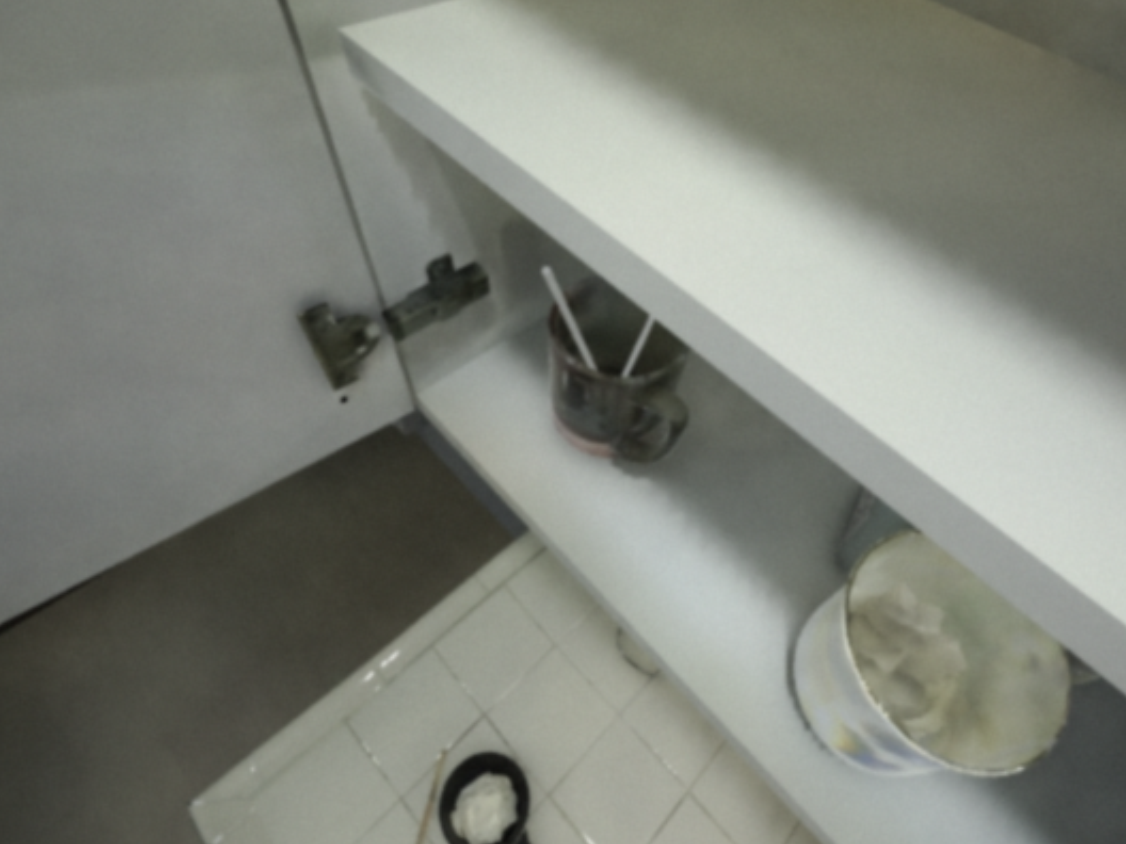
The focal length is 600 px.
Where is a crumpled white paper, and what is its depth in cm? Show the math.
Position in the image: (493, 806)
Edges: (465, 787), (505, 827)
Span in the image = sqrt((505 - 465)**2 + (827 - 787)**2) = 57 px
Real span ~ 5.9 cm
Distance from the camera = focal length * real span / span in the image = 600 * 5.9 / 57 = 62.1 cm
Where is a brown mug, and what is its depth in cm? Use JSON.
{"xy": [619, 350], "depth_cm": 40.7}
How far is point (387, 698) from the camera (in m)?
0.70
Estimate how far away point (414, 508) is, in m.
1.80
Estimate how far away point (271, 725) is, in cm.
143.2
